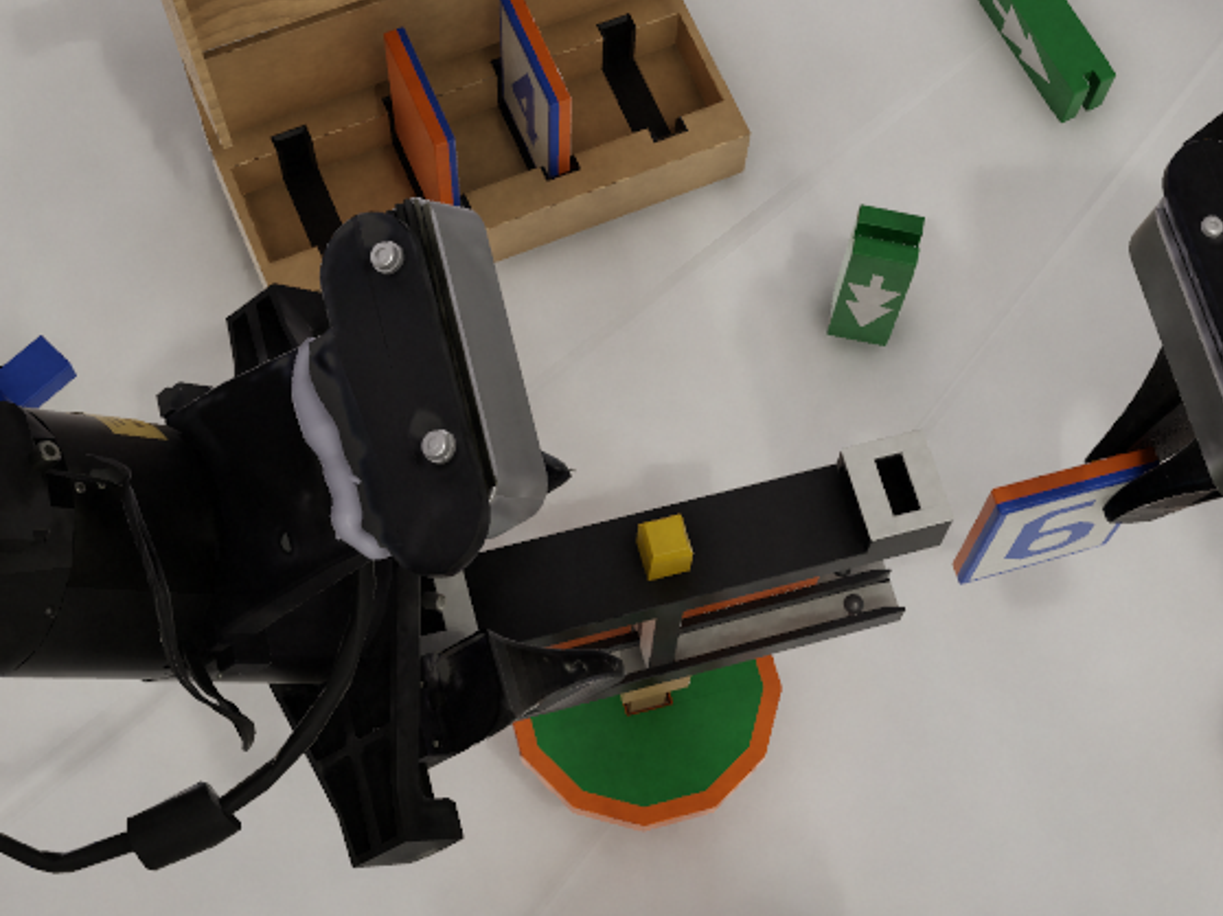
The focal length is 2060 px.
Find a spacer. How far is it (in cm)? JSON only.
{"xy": [1072, 79], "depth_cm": 81.0}
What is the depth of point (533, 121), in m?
0.766
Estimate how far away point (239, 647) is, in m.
0.439
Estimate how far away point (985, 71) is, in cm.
83.6
